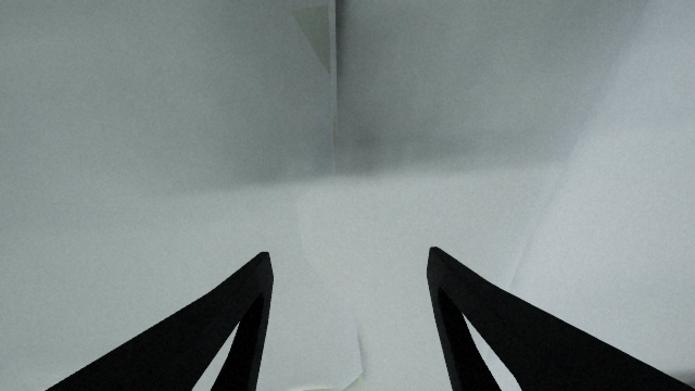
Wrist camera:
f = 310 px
From where this photo was taken, how far away is the surface at 391,79, in metres? No need to be exact. Number only. -> 0.13
Of the two, the surface at 43,163 and the surface at 404,290, which one is farther back? -> surface at 404,290
Tell me how far into the scene the surface at 5,247 sits, measured from the camera. Report lengths in metres. No need to be exact. Number only. -> 0.17
What distance is the surface at 123,299 from the camera at, in metres? No need to be exact. Number only. -> 0.19
Are the camera and the surface at 205,174 separated by more than 0.087 m? -> Yep
Compute the depth of the surface at 535,20 in camera coordinates. Report lengths in metres. No need to be exact. Number only. -> 0.12
